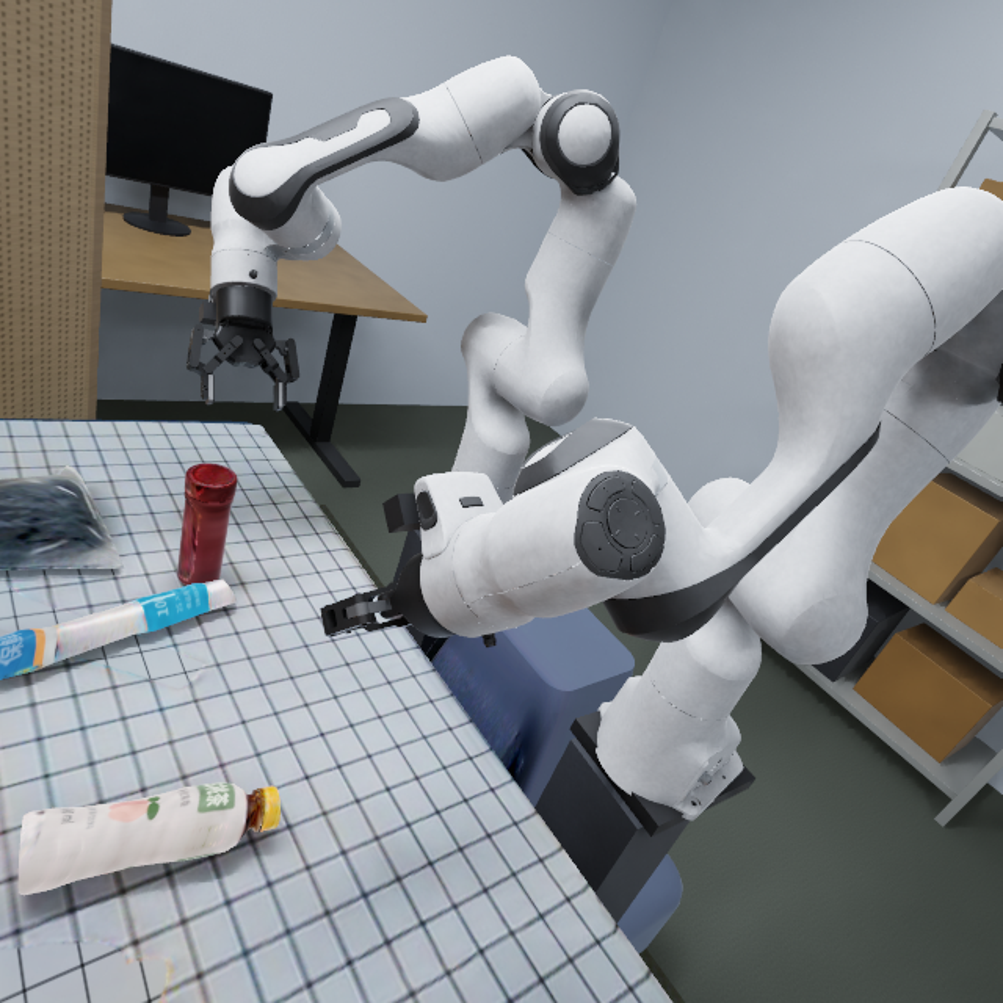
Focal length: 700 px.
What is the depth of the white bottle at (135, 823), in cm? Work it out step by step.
Actual size ≈ 5.6 cm
Opposite edges: (131, 800), (144, 865)
Apparent size = √((144 - 131)² + (865 - 800)²) = 66 px
Distance = focal length · actual size / apparent size = 700 · 5.6 / 66 = 59.4 cm
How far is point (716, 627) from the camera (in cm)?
79.8
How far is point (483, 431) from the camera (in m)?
1.105
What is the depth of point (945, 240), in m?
0.495
